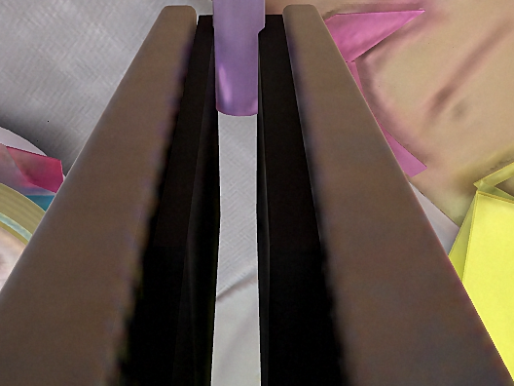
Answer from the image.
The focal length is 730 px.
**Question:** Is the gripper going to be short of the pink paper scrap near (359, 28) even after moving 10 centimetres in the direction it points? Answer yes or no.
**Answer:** No.

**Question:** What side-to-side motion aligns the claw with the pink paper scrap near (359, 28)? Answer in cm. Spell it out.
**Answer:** Right two centimetres.

